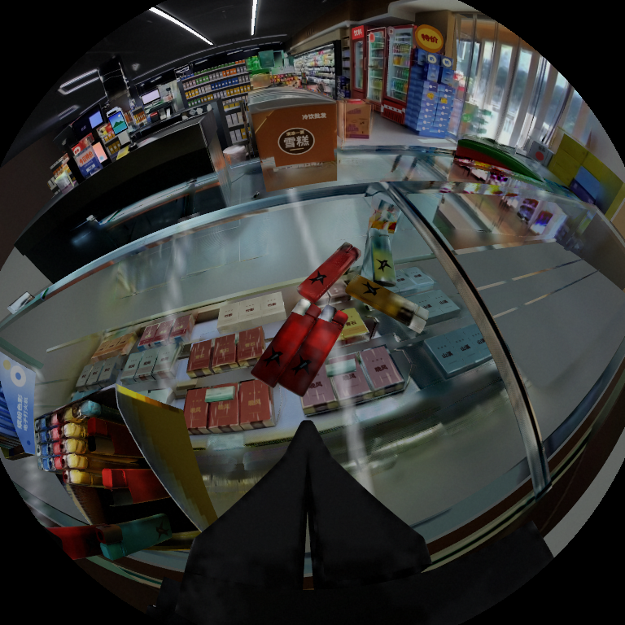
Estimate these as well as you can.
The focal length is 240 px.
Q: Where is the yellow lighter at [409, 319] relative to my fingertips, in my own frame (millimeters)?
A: Right 90 mm, up 17 mm, forward 104 mm.
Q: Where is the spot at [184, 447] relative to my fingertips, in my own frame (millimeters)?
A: Left 96 mm, down 62 mm, forward 31 mm.
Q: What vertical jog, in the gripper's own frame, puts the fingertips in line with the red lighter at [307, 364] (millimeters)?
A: Down 12 mm.
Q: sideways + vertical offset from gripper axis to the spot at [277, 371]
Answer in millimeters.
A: Left 23 mm, down 16 mm.
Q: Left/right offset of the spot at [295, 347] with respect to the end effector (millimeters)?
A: Left 10 mm.
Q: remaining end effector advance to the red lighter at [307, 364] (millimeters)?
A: 82 mm.
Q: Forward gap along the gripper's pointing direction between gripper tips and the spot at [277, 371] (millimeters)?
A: 80 mm.
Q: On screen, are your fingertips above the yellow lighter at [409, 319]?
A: No.
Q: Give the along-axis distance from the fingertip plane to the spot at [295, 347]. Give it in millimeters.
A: 94 mm.
